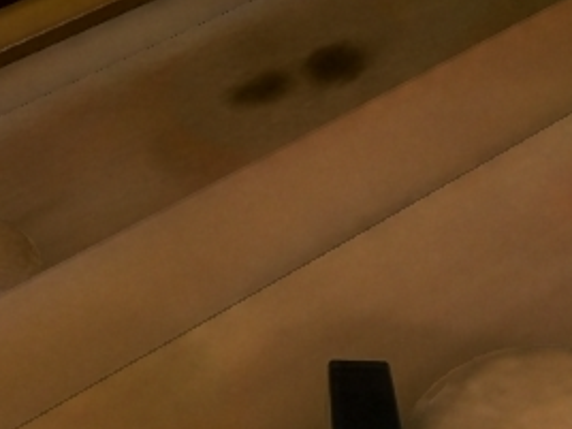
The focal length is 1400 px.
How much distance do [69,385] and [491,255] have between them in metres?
0.064

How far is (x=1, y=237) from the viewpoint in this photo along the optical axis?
1.376ft

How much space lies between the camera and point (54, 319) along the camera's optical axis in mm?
204

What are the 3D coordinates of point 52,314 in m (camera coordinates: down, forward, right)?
(0.015, 0.205, -0.034)

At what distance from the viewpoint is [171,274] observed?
20.9 cm

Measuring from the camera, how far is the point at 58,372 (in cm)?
19.7

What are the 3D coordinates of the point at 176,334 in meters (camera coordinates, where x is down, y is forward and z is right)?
(0.017, 0.201, -0.016)

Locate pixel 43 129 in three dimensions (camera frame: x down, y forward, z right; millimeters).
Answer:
(-30, 493, -86)

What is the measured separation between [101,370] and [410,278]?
0.046 metres

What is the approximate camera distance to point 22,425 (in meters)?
0.188

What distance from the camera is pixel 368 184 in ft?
0.722

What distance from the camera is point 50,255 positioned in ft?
1.506

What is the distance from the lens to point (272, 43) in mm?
522

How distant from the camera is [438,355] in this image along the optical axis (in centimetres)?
19.6
